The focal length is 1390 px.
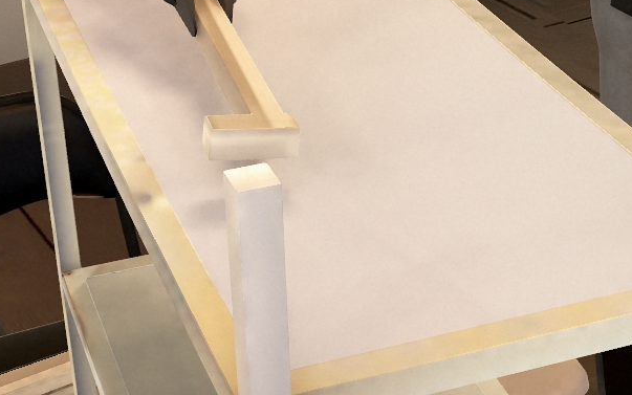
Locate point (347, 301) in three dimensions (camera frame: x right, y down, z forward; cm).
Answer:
(1.3, 4.3, 57.8)

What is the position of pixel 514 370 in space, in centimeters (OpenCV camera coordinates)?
(7.9, 6.9, 55.8)

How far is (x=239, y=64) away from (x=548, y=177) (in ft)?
0.532

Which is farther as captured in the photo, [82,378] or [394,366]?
[82,378]

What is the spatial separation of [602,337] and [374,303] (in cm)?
9.3

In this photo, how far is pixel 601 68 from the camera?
134.0 cm

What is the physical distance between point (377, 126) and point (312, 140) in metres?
0.036

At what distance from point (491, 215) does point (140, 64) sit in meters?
0.243

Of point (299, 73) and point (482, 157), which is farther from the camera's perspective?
point (299, 73)

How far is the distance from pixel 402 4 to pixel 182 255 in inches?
11.79

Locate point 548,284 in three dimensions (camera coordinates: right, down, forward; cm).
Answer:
(9.8, 3.7, 58.6)

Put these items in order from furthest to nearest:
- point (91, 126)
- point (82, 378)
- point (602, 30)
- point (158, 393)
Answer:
point (602, 30), point (82, 378), point (158, 393), point (91, 126)

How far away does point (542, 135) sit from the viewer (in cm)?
70.0

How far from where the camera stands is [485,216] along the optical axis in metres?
0.634

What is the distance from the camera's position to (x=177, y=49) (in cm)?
79.5

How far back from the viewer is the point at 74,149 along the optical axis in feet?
6.340

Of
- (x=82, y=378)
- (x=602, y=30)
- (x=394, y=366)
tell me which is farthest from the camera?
(x=602, y=30)

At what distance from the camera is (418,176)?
66.6 centimetres

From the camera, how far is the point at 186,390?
0.932 metres

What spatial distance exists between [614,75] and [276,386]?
887 millimetres

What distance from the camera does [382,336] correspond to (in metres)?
0.557

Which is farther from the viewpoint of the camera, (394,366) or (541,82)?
(541,82)

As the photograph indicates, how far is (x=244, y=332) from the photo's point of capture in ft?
1.585
